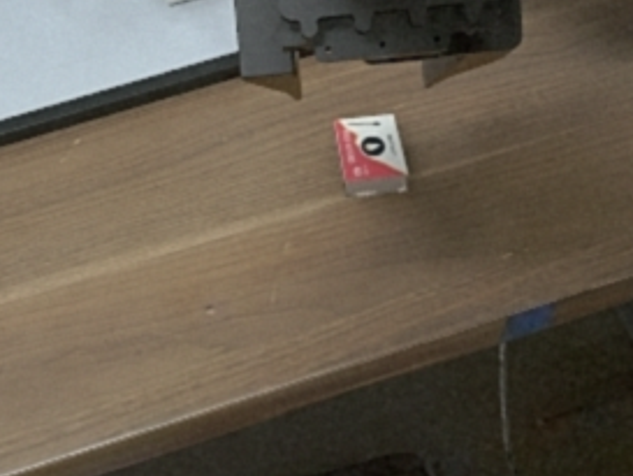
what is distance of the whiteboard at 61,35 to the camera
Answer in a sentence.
I'd estimate 0.666 m.
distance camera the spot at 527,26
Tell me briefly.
Maybe 0.667 m.
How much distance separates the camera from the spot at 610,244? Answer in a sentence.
It's 0.530 m away.
